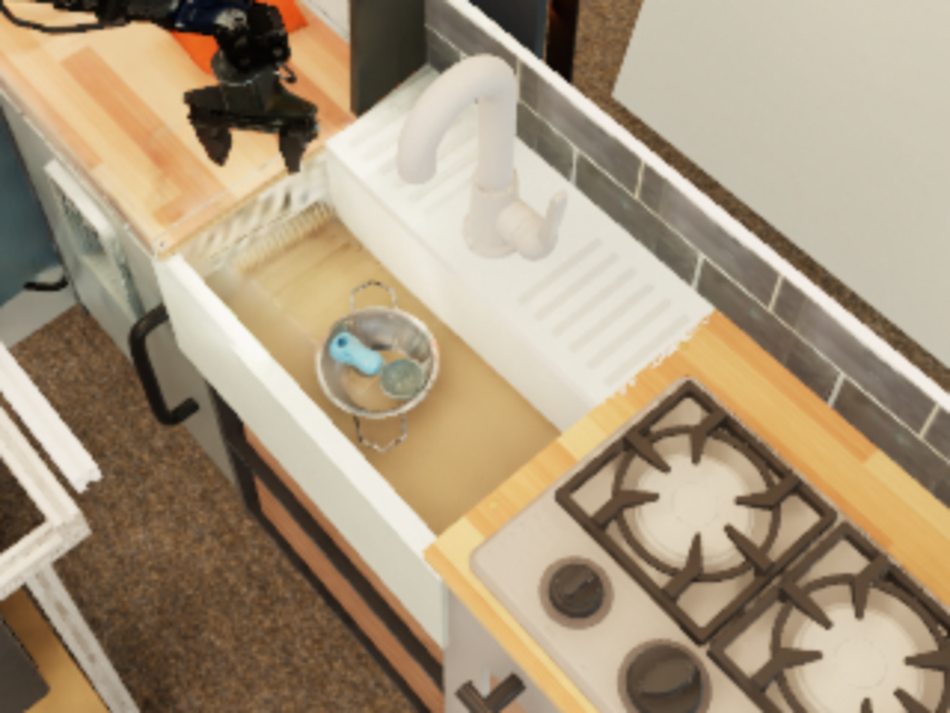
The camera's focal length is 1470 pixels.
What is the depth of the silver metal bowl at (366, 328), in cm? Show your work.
Real span ≈ 9.7 cm
Edge pixels: (321, 338), (427, 392)
Apparent span = √((427 - 321)² + (392 - 338)²) = 119 px
Distance = focal length × real span / apparent span = 1470 × 9.7 / 119 = 119.8 cm
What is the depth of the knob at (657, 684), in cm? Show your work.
Real span ≈ 4.7 cm
Edge pixels: (627, 684), (703, 684)
Apparent span = 703 - 627 = 76 px
Distance = focal length × real span / apparent span = 1470 × 4.7 / 76 = 90.9 cm
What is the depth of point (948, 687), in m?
0.89
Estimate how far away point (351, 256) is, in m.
1.25
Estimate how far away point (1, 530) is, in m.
1.58
